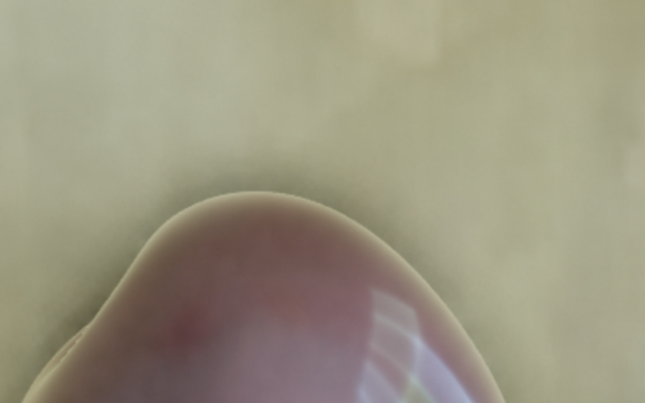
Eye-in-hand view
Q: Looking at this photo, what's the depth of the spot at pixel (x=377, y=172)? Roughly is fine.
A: About 17 cm
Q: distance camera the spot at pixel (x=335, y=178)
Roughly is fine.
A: About 17 cm
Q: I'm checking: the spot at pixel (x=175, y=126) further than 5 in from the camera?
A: Yep
